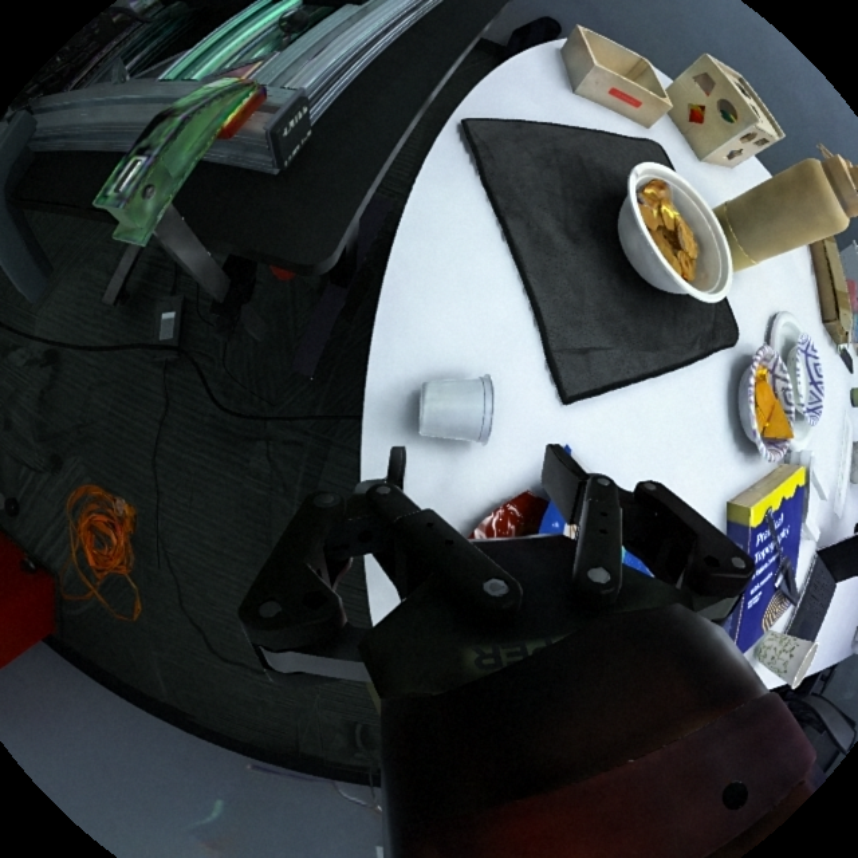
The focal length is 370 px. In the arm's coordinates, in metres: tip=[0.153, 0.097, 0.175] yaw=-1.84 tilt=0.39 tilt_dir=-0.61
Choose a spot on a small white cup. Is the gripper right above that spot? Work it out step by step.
Small white cup: at (447, 406)
Going straight down, the gripper lands at: (432, 448)
Offset right in the picture: about 0.001 m
Offset up in the picture: about 0.028 m
Picture right, in the arm's axes = (cos(yaw), sin(yaw)) = (cos(-1.84), sin(-1.84)) = (-0.266, -0.964)
Picture up, in the arm's axes = (-sin(yaw), cos(yaw)) = (0.964, -0.266)
Move = offset right * picture right + offset up * picture up = 0.001 * (-0.266, -0.964) + 0.028 * (0.964, -0.266) = (0.027, -0.008) m
Goal = tip + move = (0.153, 0.097) + (0.027, -0.008) = (0.180, 0.089) m
Distance to move = sqrt(0.027^2 + (-0.008)^2) = 0.028 m
Lined up (within 0.02 m)? 0.028 >= 0.02, so no
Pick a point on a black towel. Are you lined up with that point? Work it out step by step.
Black towel: at (547, 164)
Going straight down, the gripper lands at: (432, 448)
Offset right in the picture: about 0.123 m
Offset up in the picture: about 0.284 m
Picture right, in the arm's axes = (cos(yaw), sin(yaw)) = (cos(-1.84), sin(-1.84)) = (-0.266, -0.964)
Picture up, in the arm's axes = (-sin(yaw), cos(yaw)) = (0.964, -0.266)
Move = offset right * picture right + offset up * picture up = 0.123 * (-0.266, -0.964) + 0.284 * (0.964, -0.266) = (0.241, -0.194) m
Goal = tip + move = (0.153, 0.097) + (0.241, -0.194) = (0.394, -0.097) m
Distance to move = sqrt(0.241^2 + (-0.194)^2) = 0.309 m
Lined up (within 0.02 m)? 0.309 >= 0.02, so no
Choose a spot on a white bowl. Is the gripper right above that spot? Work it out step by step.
White bowl: at (713, 239)
Going straight down, the gripper lands at: (432, 448)
Offset right in the picture: about 0.307 m
Offset up in the picture: about 0.219 m
Picture right, in the arm's axes = (cos(yaw), sin(yaw)) = (cos(-1.84), sin(-1.84)) = (-0.266, -0.964)
Picture up, in the arm's axes = (-sin(yaw), cos(yaw)) = (0.964, -0.266)
Move = offset right * picture right + offset up * picture up = 0.307 * (-0.266, -0.964) + 0.219 * (0.964, -0.266) = (0.129, -0.354) m
Goal = tip + move = (0.153, 0.097) + (0.129, -0.354) = (0.282, -0.257) m
Distance to move = sqrt(0.129^2 + (-0.354)^2) = 0.377 m
Lined up (within 0.02 m)? 0.377 >= 0.02, so no
